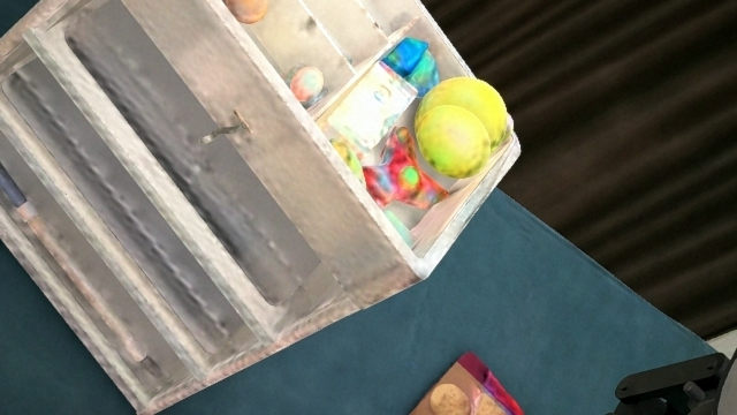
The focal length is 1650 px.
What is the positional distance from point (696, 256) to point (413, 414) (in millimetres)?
595

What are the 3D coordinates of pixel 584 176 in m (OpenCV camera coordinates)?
(0.210, -0.030, 1.608)

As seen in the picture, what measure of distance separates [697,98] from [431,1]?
0.307 metres

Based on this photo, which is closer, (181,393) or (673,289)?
(181,393)

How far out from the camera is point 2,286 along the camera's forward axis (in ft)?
2.967

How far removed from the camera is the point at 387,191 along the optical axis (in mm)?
806

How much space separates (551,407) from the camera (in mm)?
1133

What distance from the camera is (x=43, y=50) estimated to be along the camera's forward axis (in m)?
0.811

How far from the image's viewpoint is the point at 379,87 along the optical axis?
2.693 feet

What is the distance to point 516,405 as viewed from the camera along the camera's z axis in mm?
1097

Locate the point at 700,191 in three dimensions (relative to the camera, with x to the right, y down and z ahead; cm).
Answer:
(30.7, -1.4, 152.6)

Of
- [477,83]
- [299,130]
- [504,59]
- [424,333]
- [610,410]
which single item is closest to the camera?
[299,130]

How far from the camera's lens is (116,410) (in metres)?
0.921

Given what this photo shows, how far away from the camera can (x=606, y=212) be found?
63.22 inches

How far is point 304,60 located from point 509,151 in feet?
0.406

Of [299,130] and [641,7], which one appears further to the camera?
[641,7]

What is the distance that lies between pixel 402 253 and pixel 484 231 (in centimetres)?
40.4
